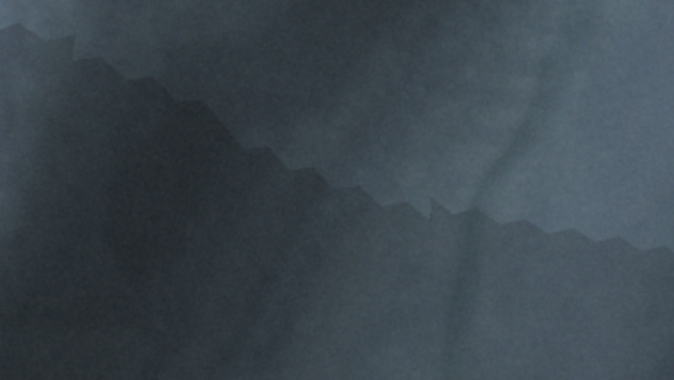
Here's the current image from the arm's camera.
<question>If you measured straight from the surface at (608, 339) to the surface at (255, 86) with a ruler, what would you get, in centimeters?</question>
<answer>5.4</answer>
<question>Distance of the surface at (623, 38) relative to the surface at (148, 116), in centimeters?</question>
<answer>7.1</answer>
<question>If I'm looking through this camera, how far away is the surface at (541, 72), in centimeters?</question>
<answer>22.4</answer>
